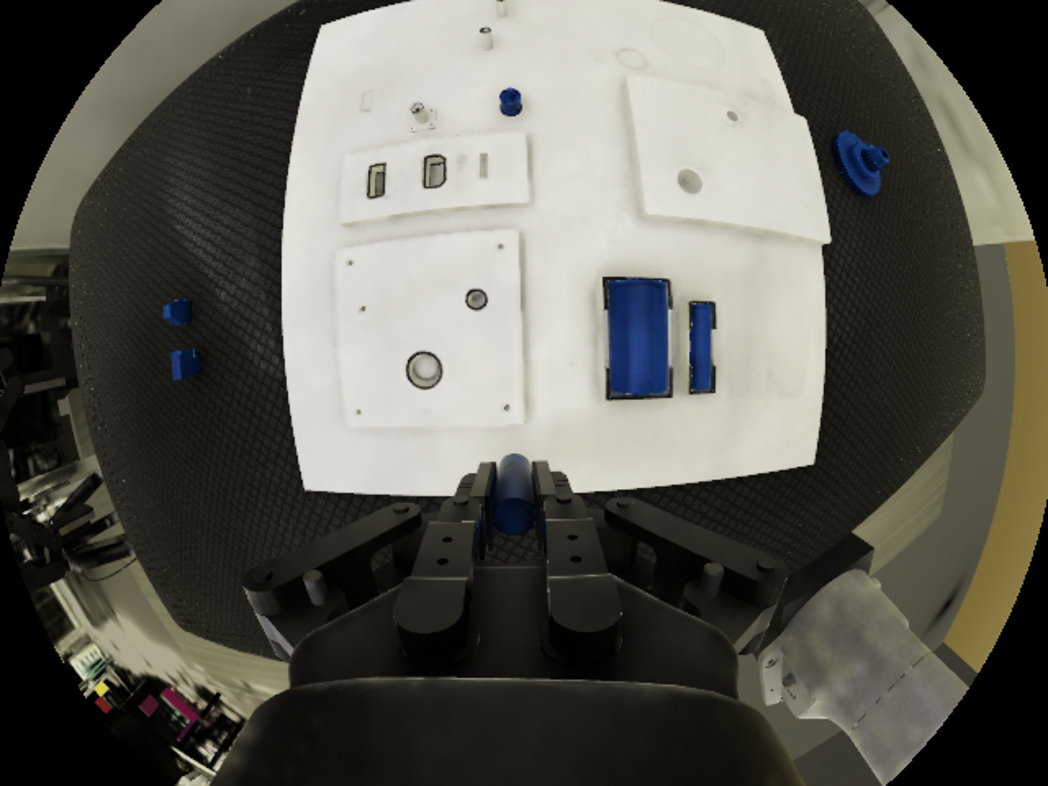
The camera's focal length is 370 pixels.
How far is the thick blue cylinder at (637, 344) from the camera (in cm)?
18.7
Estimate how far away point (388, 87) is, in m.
0.18
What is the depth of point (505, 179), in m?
0.18
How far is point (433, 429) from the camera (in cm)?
21.7
